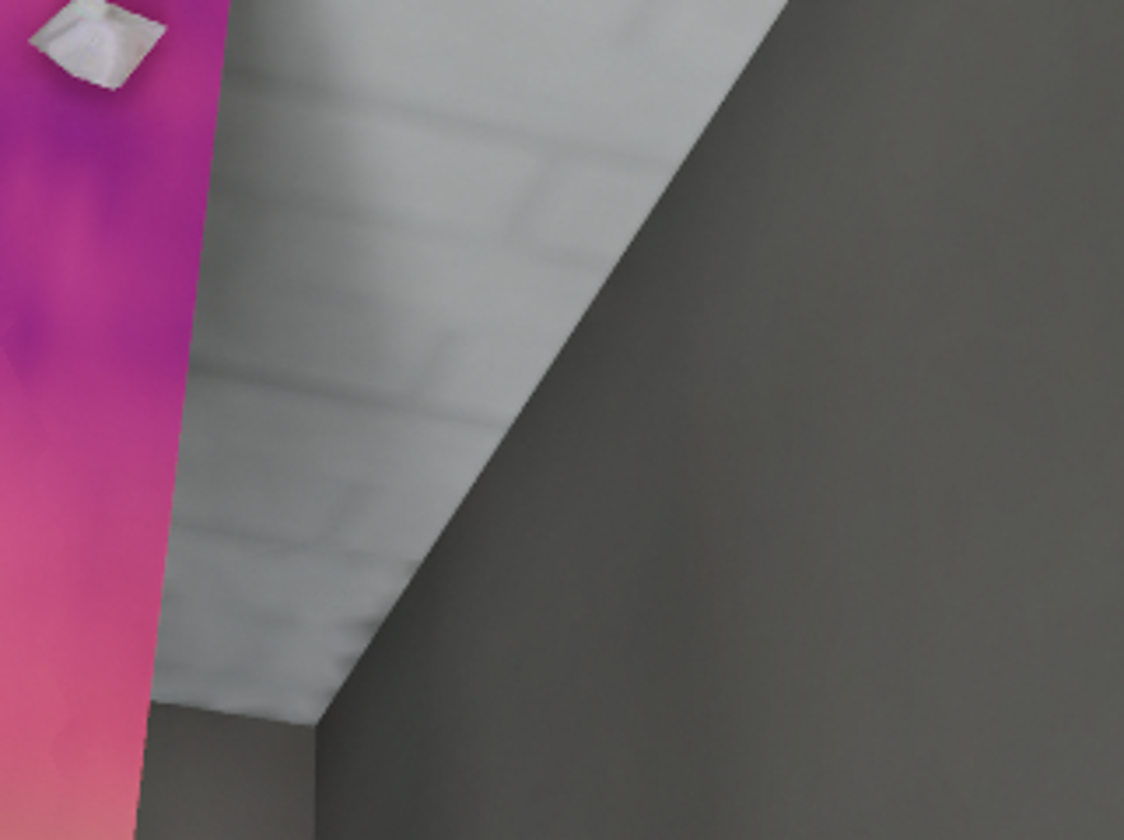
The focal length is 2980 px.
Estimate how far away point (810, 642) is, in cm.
117.8
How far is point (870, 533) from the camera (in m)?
1.146
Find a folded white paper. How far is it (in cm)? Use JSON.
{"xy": [113, 50], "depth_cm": 106.7}
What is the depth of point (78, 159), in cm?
105.3
